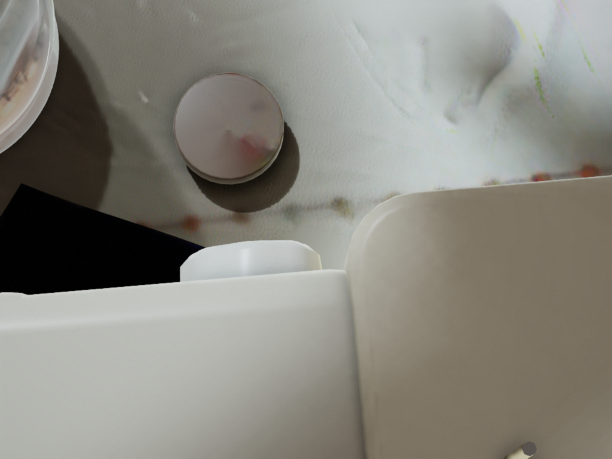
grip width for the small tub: 4.7 cm
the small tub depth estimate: 91.6 cm
